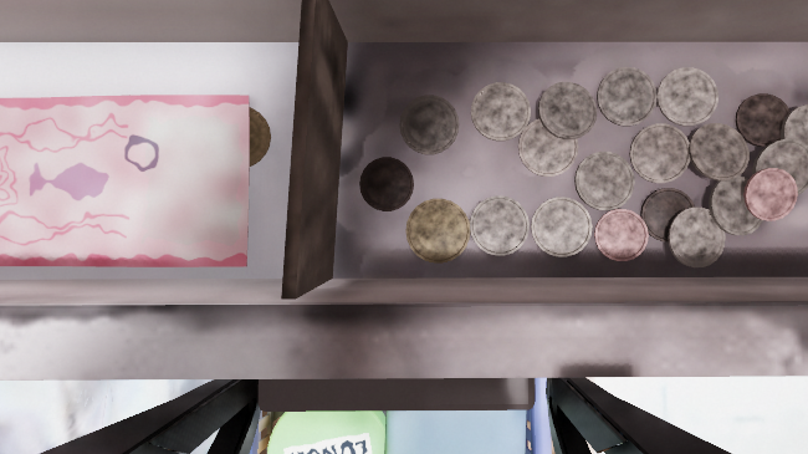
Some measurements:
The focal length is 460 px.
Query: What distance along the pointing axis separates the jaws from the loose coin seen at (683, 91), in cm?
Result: 5.7 centimetres forward.
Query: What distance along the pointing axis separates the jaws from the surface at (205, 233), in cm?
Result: 3.0 centimetres forward.
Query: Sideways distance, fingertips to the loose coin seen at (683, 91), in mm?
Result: 107 millimetres right.
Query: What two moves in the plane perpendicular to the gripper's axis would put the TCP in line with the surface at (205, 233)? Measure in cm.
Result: Shift 7.5 centimetres left and 4.3 centimetres up.
